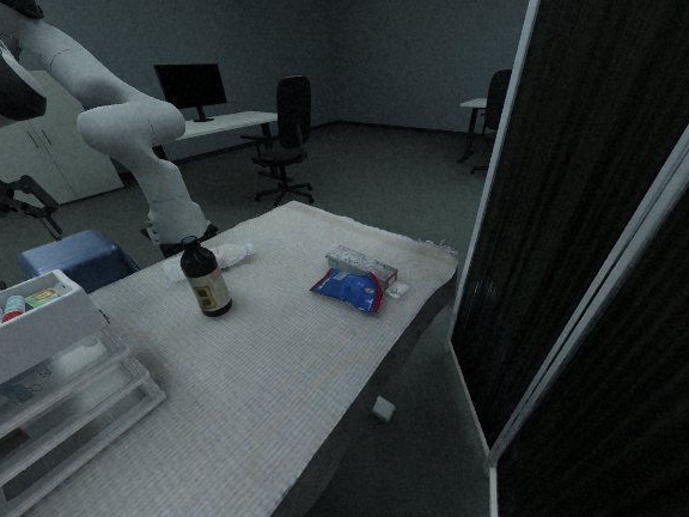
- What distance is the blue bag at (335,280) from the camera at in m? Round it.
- About 0.69 meters
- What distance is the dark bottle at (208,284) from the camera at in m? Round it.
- About 0.59 meters
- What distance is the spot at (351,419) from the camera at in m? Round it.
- About 0.48 meters
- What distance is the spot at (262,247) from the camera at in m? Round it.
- About 0.89 meters
